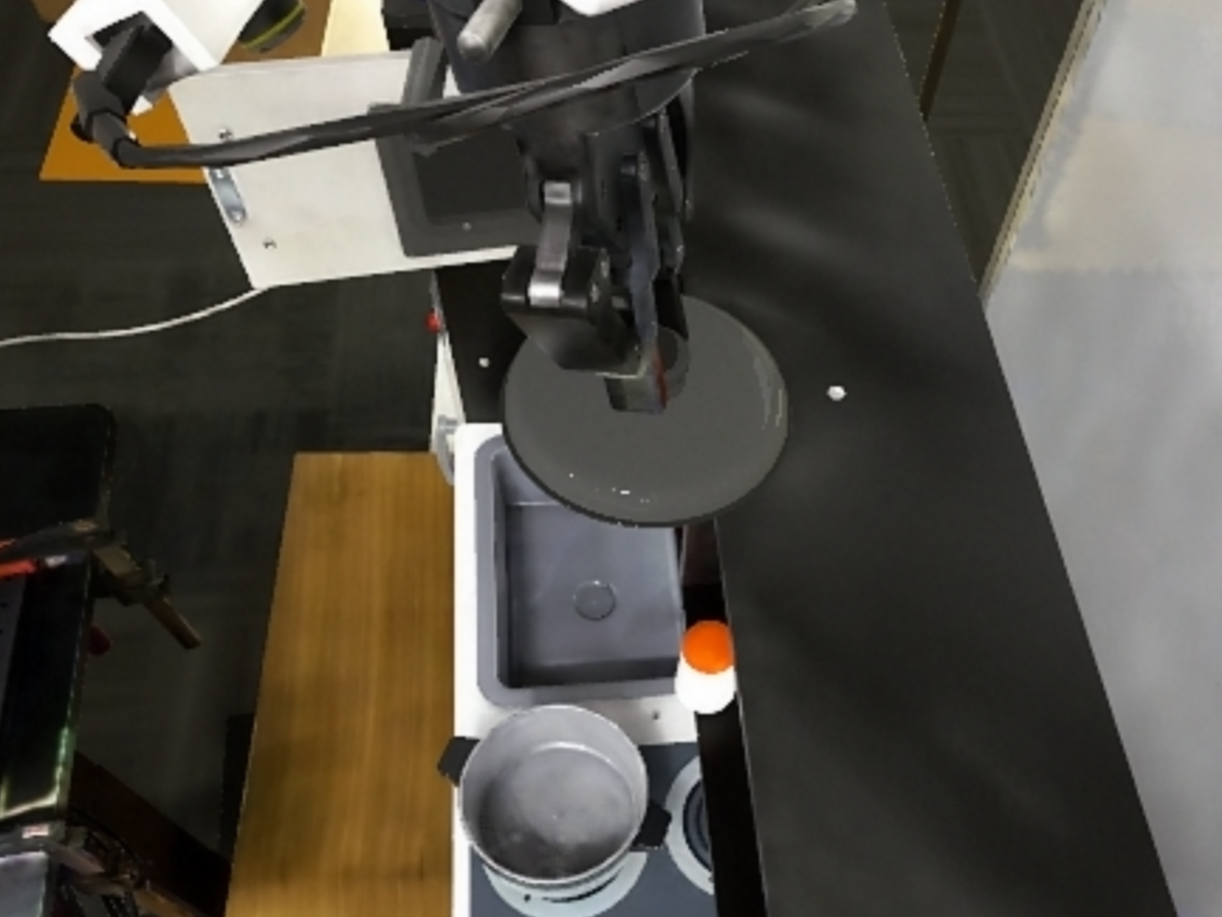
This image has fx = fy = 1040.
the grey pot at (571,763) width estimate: 12.8 centimeters
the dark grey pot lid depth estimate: 39.8 centimeters
